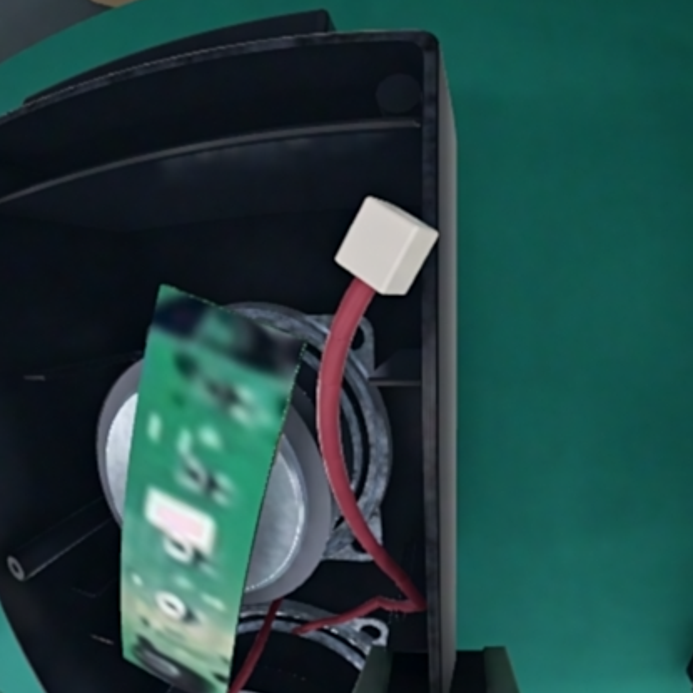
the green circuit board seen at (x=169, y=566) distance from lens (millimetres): 76
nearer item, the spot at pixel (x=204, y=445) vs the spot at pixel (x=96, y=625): spot at pixel (x=204, y=445)
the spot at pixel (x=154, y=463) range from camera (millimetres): 74
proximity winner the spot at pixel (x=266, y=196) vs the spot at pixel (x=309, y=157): spot at pixel (x=309, y=157)
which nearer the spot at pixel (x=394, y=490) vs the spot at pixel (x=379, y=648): spot at pixel (x=379, y=648)
